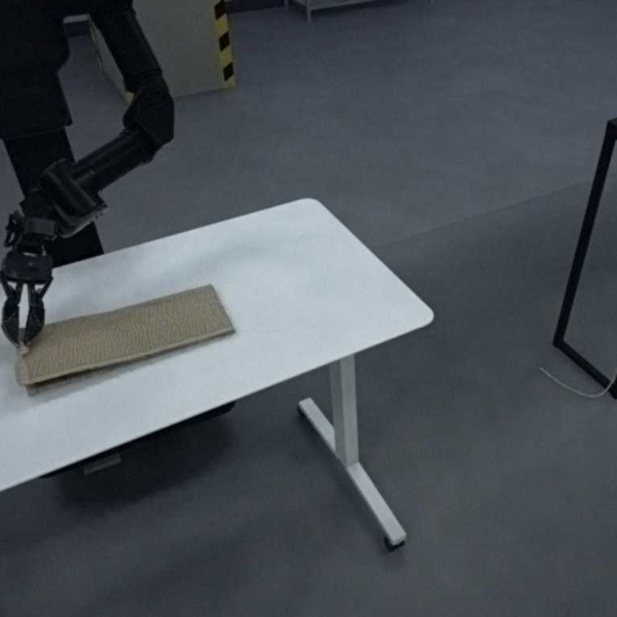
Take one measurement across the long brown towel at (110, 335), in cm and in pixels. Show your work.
Real size ~ 39.6 cm
Edges: (15, 365), (220, 302)
Apparent size = sqrt((220 - 15)**2 + (365 - 302)**2) = 214 px
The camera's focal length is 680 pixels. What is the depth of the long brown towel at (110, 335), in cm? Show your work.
Depth = focal length * real size / apparent size = 680 * 39.6 / 214 = 125.8 cm
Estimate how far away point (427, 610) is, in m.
1.759
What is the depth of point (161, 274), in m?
1.533
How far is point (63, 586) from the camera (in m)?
1.800
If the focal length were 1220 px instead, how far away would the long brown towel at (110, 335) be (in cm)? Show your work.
Depth = focal length * real size / apparent size = 1220 * 39.6 / 214 = 225.8 cm
